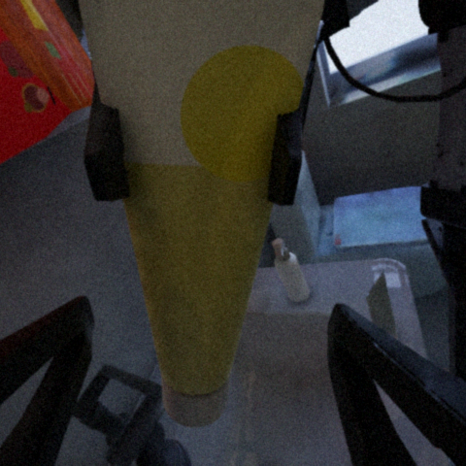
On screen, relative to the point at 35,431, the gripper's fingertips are higher.
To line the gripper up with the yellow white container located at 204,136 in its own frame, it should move 0.1 cm left and 5.9 cm up.
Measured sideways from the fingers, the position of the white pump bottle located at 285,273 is 13.0 cm right.
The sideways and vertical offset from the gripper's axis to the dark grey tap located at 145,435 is 6.0 cm left and 21.0 cm down.
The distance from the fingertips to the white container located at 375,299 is 35.6 cm.
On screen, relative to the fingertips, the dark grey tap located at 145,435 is lower.
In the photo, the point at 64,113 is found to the left of the gripper.
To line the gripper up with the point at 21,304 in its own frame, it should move 27.3 cm left and 21.0 cm down.
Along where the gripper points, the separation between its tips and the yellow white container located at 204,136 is 1.1 cm.
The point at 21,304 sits 40.5 cm from the gripper's fingertips.
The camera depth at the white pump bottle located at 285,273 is 51.2 cm.
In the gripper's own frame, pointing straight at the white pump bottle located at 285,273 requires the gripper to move down.
